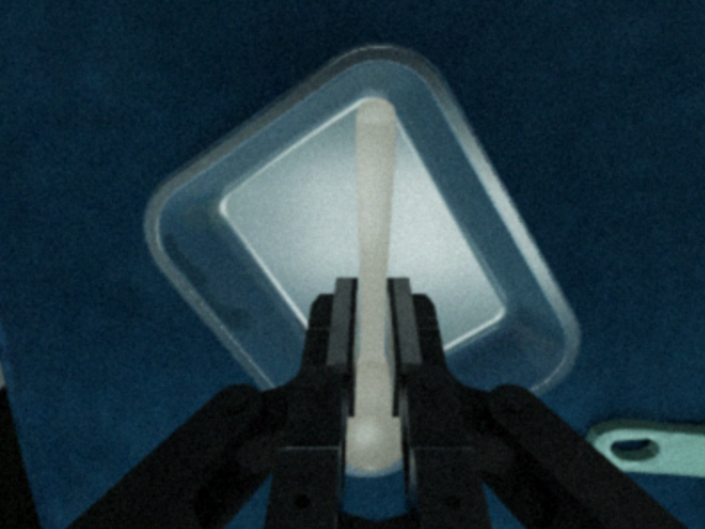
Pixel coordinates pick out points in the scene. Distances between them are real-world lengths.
est. distance the spot at pixel (554, 478) to the spot at pixel (24, 483):
439 mm
the spot at pixel (337, 449) depth (from camera):
92 mm
farther from lens, the spot at pixel (422, 390) or the spot at pixel (24, 483):
The spot at pixel (24, 483)
camera range to the spot at pixel (267, 414):
109 mm
distance from camera to the spot at pixel (554, 478):
90 mm
the spot at pixel (248, 472) depth:
111 mm
range the spot at pixel (422, 390) to the spot at pixel (248, 472):
46 mm
